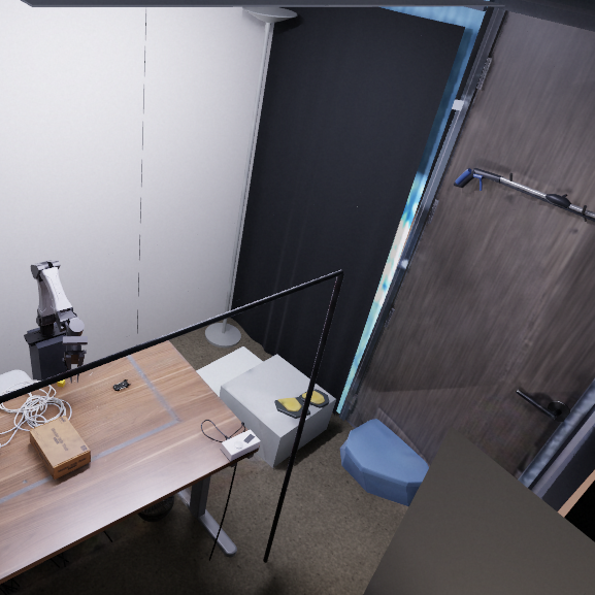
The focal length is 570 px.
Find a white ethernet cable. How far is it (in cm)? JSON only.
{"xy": [55, 399], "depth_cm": 226.7}
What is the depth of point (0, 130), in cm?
255.1
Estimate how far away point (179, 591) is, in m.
2.579
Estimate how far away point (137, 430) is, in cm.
220.5
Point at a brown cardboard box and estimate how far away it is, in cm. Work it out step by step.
Position in the image: (68, 449)
Edge pixels: (45, 422), (75, 470)
Size in pixels = √((75 - 45)² + (470 - 422)²) = 57 px
Physical size ≈ 21.4 cm
Distance = focal length · physical size / size in pixels = 570 · 21.4 / 57 = 214.0 cm
